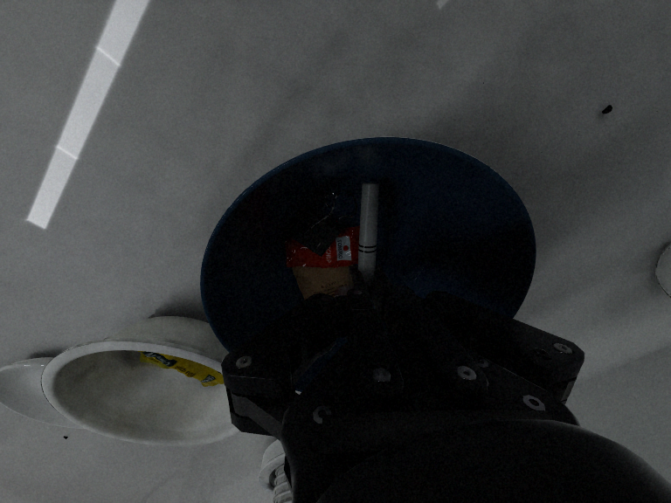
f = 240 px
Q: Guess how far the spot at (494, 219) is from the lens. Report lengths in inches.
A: 4.8
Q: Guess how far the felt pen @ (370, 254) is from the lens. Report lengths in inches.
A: 6.0
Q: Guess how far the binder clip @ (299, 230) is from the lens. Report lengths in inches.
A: 6.4
